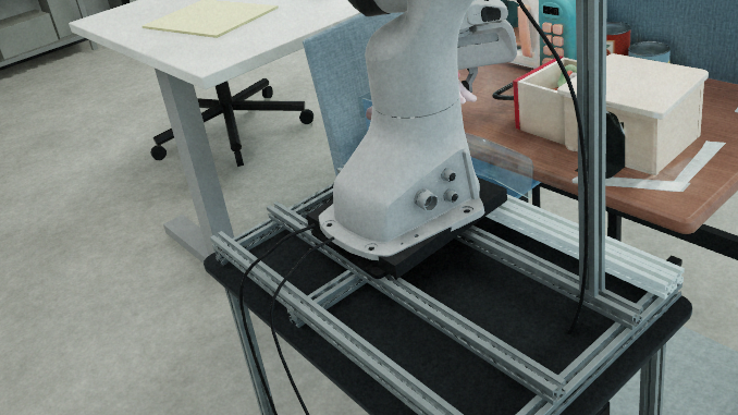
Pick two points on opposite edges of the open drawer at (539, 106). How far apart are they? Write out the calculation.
Real size ≈ 11.6 cm
Edges: (522, 75), (558, 142)
Apparent size = √((558 - 522)² + (142 - 75)²) = 76 px
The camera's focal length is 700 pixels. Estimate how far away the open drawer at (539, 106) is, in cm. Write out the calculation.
Distance = focal length × real size / apparent size = 700 × 11.6 / 76 = 106.8 cm
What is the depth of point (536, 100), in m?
1.055
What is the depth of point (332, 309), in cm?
84.9
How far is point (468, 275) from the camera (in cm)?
86.6
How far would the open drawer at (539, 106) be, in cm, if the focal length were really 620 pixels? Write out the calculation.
Distance = focal length × real size / apparent size = 620 × 11.6 / 76 = 94.6 cm
